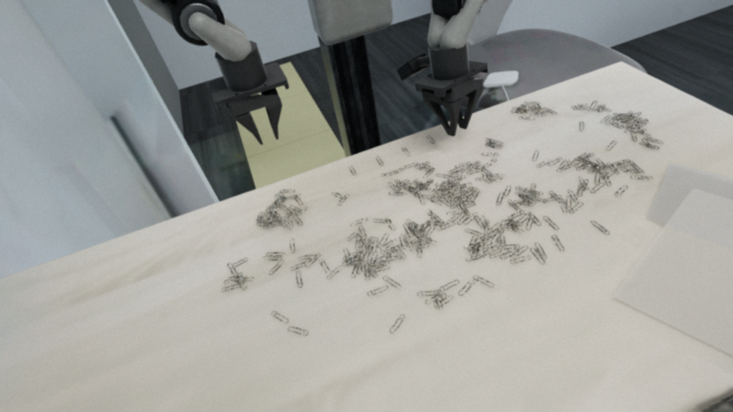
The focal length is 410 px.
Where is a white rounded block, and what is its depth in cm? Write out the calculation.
Position in the image: (510, 80)
Edges: (485, 80), (518, 77)
Size in pixels = sqrt((518 - 485)^2 + (80 - 77)^2) = 33 px
Actual size ≈ 9.6 cm
Distance from the camera = focal length * actual size / size in pixels = 410 * 9.6 / 33 = 119.3 cm
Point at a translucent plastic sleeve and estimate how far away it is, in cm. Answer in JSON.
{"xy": [707, 210], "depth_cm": 53.0}
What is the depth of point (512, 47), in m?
1.421
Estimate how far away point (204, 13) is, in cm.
48.1
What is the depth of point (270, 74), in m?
0.583
